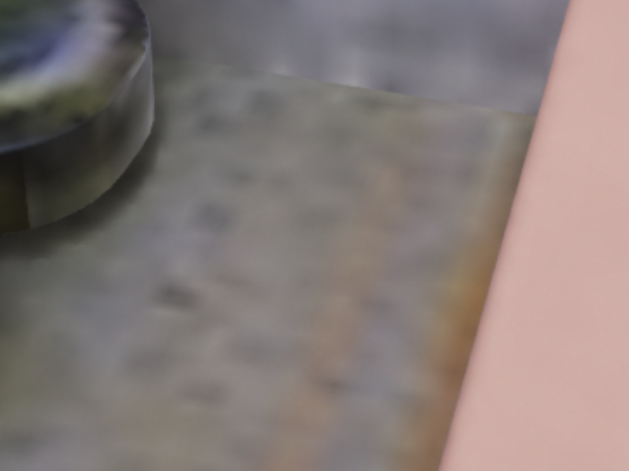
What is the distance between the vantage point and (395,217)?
1.312ft

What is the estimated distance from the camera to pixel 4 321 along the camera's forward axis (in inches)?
14.74

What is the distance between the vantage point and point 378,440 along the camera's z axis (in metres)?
0.35

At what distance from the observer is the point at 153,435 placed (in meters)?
0.35

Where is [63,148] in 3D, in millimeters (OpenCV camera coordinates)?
(-46, -16, 374)

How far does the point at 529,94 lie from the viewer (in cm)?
42.5

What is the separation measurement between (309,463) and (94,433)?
38mm

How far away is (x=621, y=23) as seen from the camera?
34.5 cm

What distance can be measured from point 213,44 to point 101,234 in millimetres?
63

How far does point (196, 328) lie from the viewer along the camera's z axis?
14.70 inches

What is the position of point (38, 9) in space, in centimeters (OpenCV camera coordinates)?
(-5.4, -4.4, 39.9)

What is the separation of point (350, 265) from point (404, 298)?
14 millimetres

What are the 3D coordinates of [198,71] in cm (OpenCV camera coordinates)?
(-2.5, -3.5, 43.9)

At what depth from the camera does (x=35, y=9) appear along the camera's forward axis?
0.40 meters

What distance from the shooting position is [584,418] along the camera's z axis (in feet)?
0.88

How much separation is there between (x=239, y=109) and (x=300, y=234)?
1.74 inches
